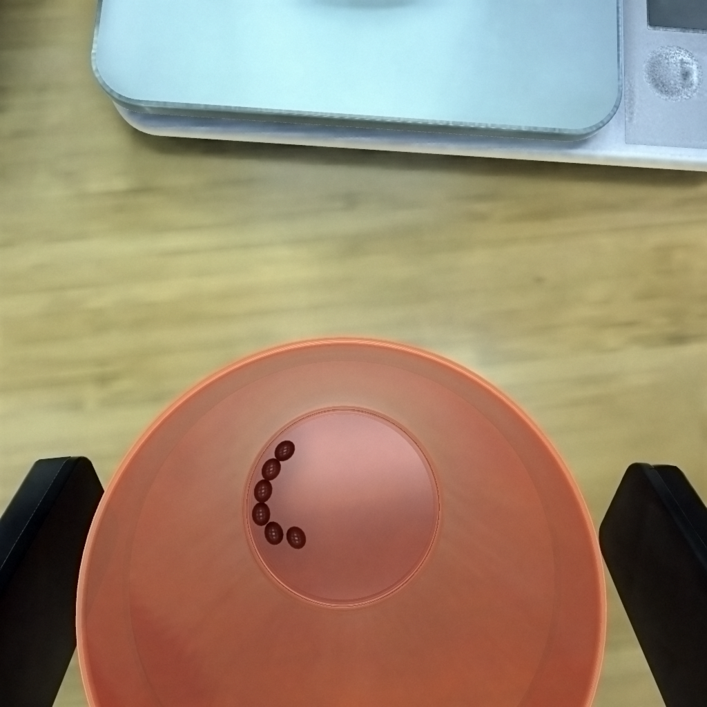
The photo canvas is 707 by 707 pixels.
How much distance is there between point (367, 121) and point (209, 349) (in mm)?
81

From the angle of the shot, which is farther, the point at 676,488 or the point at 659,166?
the point at 659,166

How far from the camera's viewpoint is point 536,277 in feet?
0.547

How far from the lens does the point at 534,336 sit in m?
0.164

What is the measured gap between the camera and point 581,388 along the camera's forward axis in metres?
0.162

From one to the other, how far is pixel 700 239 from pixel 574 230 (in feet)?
0.138

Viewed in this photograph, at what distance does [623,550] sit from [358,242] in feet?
0.375

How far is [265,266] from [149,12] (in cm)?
7.6

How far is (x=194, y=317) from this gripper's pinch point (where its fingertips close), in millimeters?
85

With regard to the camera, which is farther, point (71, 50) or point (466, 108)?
point (71, 50)

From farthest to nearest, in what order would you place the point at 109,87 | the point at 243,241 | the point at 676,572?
the point at 243,241, the point at 109,87, the point at 676,572

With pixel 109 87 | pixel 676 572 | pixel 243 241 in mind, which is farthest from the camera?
pixel 243 241

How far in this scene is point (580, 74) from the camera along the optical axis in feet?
0.480

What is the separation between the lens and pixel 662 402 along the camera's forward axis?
16.3cm

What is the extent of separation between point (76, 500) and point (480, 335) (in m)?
0.121

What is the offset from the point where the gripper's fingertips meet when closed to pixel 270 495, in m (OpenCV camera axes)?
(-0.025, 0.025, 0.052)

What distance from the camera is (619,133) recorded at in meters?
0.156

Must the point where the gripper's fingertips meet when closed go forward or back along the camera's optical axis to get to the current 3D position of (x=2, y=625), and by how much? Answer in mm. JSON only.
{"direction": "back", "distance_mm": 36}

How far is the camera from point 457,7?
0.148 meters

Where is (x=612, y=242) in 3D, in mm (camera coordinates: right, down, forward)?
(84, -36, 169)

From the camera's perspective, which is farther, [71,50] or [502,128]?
[71,50]

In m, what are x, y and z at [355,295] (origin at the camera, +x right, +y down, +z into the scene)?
(0.001, -0.018, 0.164)

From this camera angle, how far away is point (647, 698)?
0.496 ft

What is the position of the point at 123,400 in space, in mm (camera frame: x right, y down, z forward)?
(-70, 14, 157)

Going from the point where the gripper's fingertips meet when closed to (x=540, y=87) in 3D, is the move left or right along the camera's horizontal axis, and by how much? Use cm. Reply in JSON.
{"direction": "right", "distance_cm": 5.2}

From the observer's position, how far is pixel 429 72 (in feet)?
0.475
